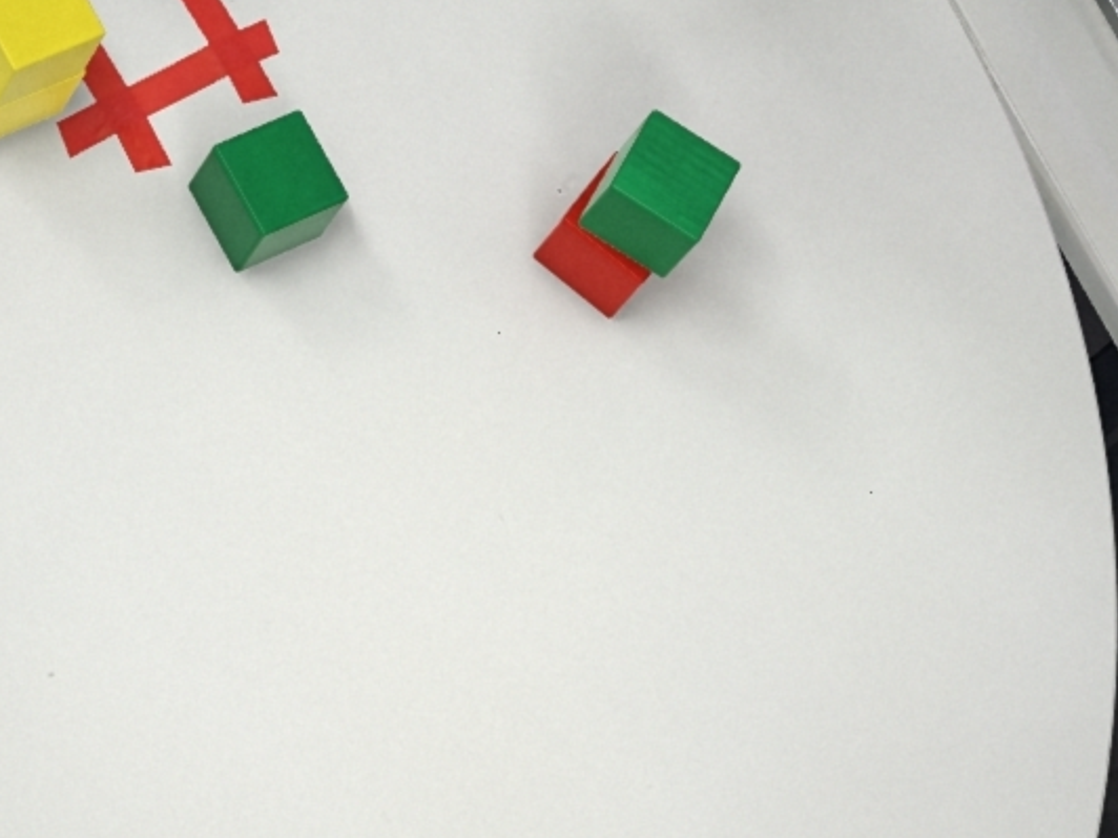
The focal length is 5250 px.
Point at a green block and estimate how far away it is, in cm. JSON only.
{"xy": [644, 215], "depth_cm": 246.0}
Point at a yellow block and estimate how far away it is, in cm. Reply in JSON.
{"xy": [3, 38], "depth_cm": 237.6}
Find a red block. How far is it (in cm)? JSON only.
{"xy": [589, 265], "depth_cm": 251.3}
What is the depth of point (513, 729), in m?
2.450
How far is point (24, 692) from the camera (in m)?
2.377
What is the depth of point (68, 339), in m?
2.444
